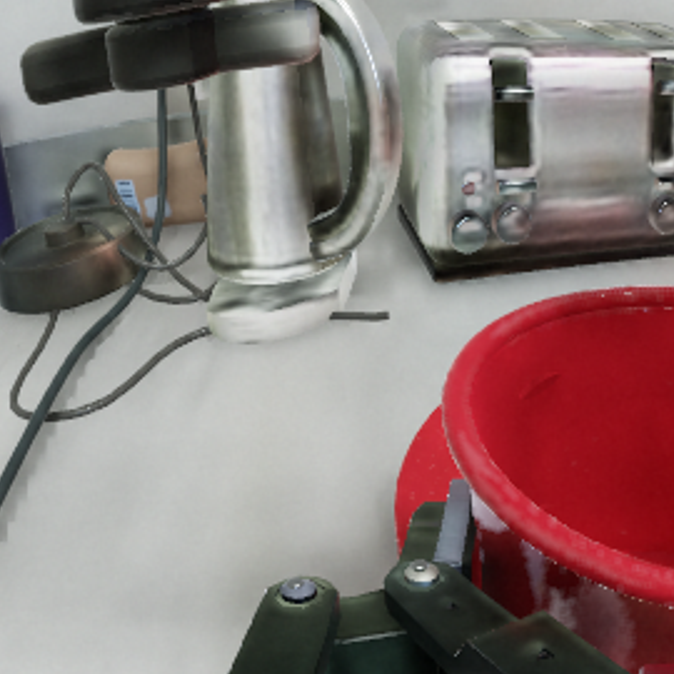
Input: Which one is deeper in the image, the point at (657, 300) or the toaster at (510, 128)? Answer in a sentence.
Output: Of the toaster at (510, 128) and the point at (657, 300), the one with the larger depth is the toaster at (510, 128).
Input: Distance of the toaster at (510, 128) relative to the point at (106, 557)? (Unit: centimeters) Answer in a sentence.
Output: Going straight from the point at (106, 557) to the toaster at (510, 128) covers 38.4 centimetres.
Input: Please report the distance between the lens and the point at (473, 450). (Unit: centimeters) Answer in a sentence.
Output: The range from the camera to the point at (473, 450) is 10.9 centimetres.
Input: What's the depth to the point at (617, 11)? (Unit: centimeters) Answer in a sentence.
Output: The point at (617, 11) has a depth from the camera of 67.0 centimetres.
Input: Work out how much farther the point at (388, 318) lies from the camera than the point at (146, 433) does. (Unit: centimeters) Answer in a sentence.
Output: Seen from the camera, the point at (388, 318) lies further off than the point at (146, 433) by about 7.7 centimetres.
